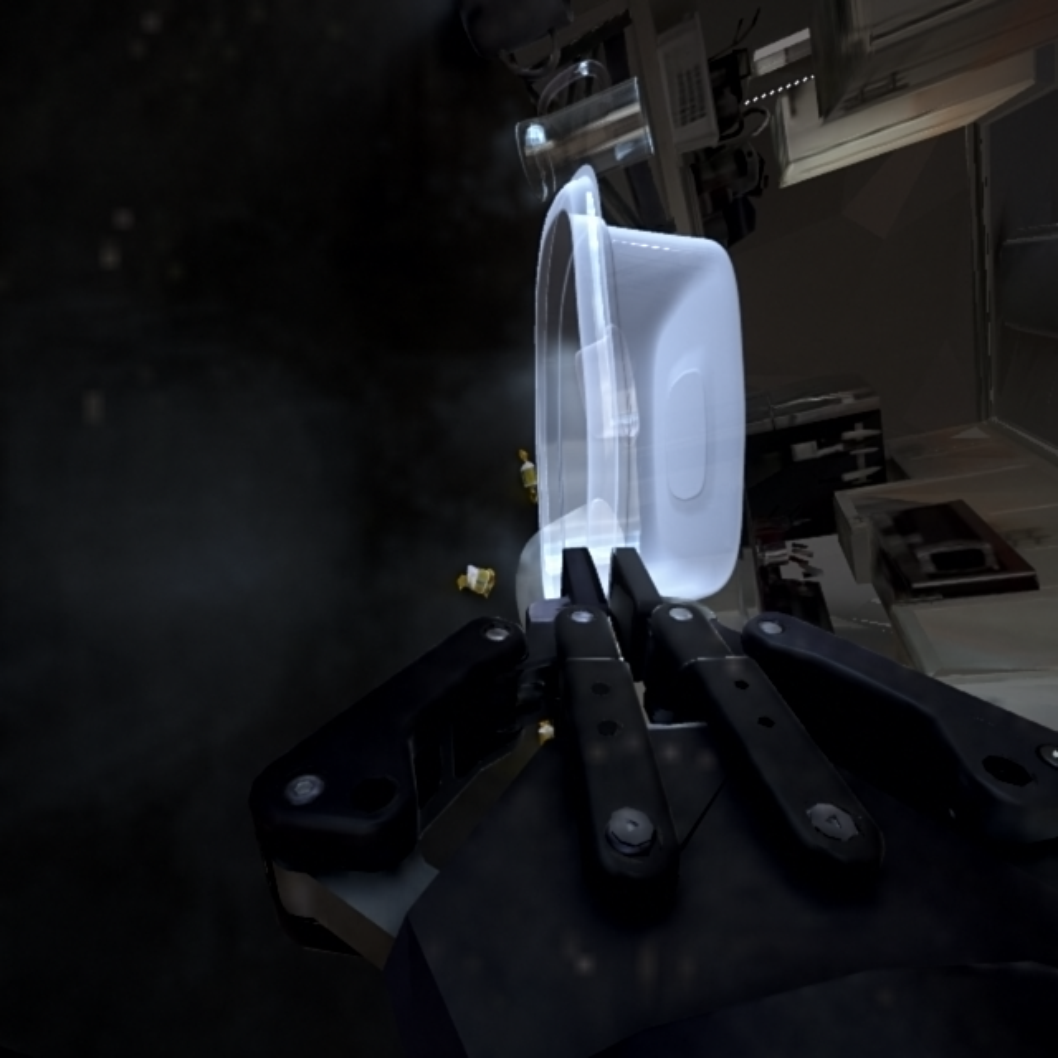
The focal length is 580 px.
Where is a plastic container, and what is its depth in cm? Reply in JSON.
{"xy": [662, 435], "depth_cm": 17.3}
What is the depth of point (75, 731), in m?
0.18
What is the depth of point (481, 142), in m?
0.62
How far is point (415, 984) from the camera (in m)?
0.06
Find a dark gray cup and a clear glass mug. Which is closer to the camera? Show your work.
Dark gray cup: at (486, 19), depth ≈ 60.8 cm
Clear glass mug: at (622, 142), depth ≈ 71.5 cm
Depths: 60.8 < 71.5
Answer: dark gray cup
